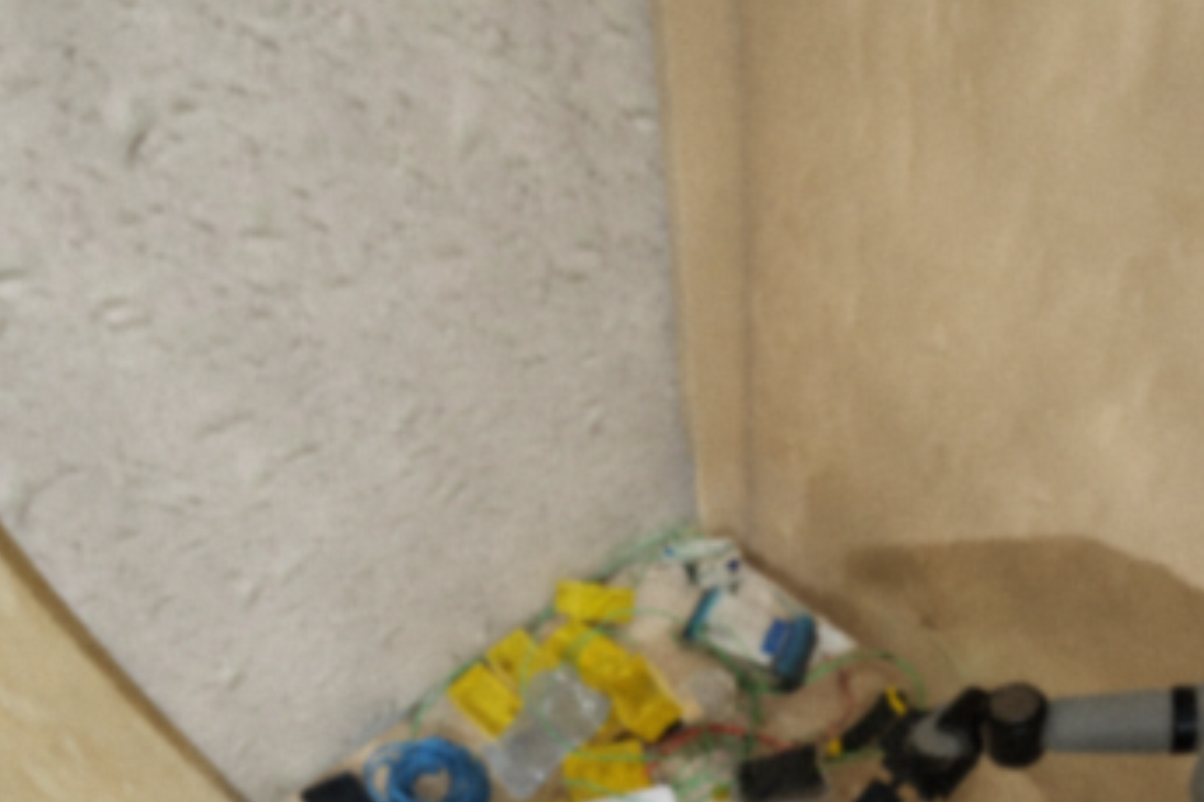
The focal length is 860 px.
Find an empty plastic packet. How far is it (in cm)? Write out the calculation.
Location: (565, 705)
Edge pixels: (497, 773), (584, 686)
Apparent size = sqrt((584 - 497)^2 + (773 - 686)^2) = 123 px
True size: about 16.2 cm
Distance = focal length * true size / apparent size = 860 * 16.2 / 123 = 113.3 cm
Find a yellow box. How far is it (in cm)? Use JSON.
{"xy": [582, 604], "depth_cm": 121.5}
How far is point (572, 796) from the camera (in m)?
1.027
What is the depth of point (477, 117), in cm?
77.5
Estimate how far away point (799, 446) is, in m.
1.249
